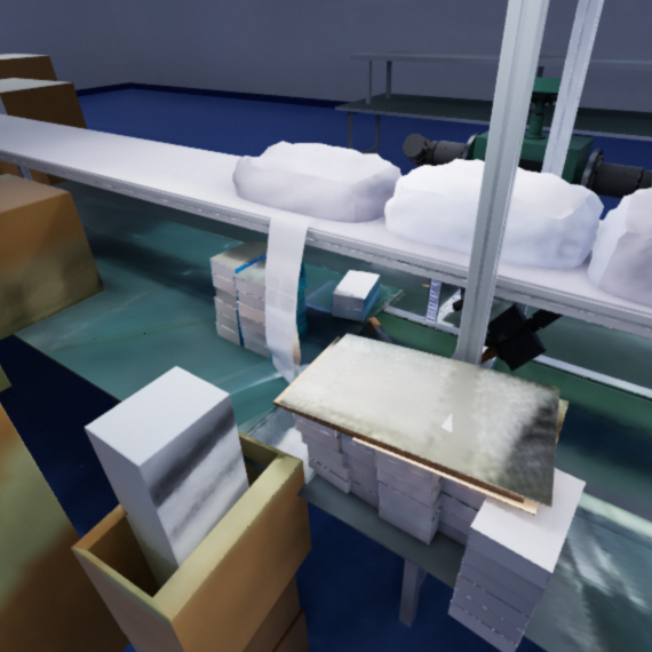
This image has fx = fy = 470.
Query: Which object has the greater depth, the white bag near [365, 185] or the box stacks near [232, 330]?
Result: the box stacks
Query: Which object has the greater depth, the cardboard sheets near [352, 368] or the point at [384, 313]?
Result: the point at [384, 313]
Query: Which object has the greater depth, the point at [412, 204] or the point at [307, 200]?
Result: the point at [307, 200]
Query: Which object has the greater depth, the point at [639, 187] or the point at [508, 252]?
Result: the point at [639, 187]
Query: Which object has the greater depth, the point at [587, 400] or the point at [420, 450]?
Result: the point at [587, 400]
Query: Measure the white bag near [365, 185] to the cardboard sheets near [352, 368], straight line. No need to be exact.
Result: 41cm
